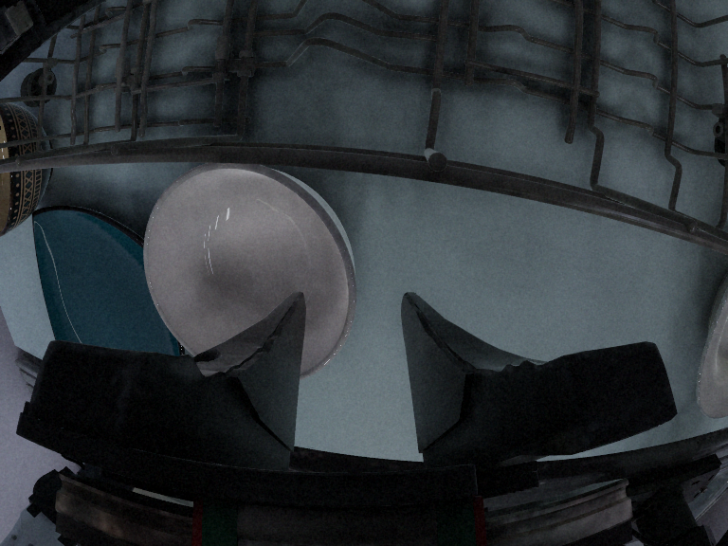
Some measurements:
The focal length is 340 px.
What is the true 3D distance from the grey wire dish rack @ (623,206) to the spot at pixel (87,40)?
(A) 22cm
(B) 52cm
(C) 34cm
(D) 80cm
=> C
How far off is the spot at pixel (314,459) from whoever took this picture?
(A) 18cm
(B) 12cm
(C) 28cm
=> C
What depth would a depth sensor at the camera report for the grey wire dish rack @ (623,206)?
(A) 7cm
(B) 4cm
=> A
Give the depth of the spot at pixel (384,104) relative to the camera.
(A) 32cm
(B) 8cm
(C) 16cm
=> C
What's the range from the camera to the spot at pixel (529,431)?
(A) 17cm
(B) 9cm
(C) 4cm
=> C
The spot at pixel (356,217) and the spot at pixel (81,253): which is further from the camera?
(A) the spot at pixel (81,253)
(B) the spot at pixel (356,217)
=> A
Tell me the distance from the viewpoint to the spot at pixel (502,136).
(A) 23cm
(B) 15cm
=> B
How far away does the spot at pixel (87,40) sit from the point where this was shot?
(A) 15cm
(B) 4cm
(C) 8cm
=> A
